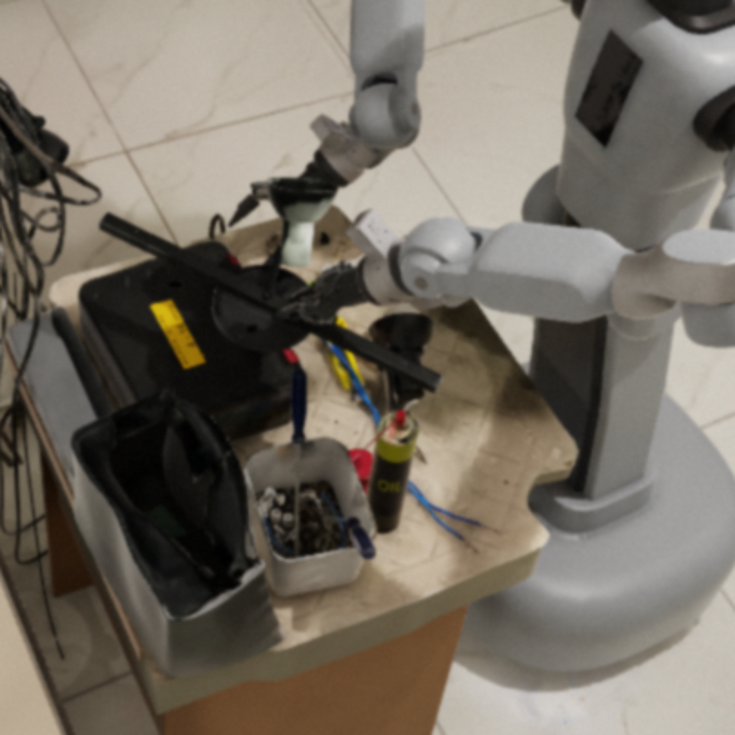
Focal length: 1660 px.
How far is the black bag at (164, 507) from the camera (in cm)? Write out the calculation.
Actual span ≈ 36.5 cm
Opposite edges: (120, 408), (234, 663)
Apparent span = √((234 − 120)² + (663 − 408)²) = 279 px
Distance from the camera = focal length × actual span / apparent span = 1660 × 36.5 / 279 = 217.2 cm
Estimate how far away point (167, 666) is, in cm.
212.4
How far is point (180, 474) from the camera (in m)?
2.197
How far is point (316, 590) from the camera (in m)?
2.247
